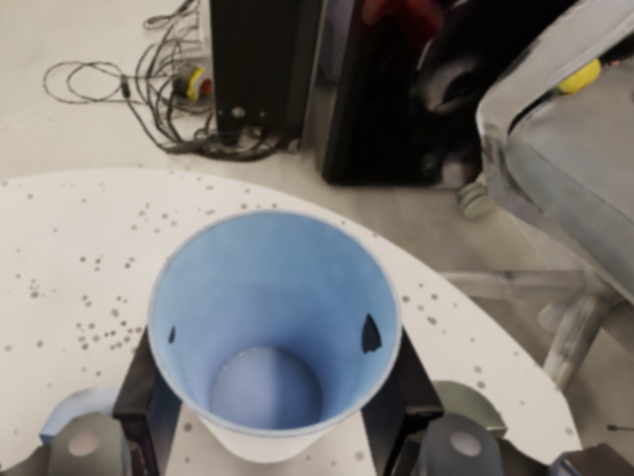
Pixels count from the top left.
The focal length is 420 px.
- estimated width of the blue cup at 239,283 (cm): 4.8
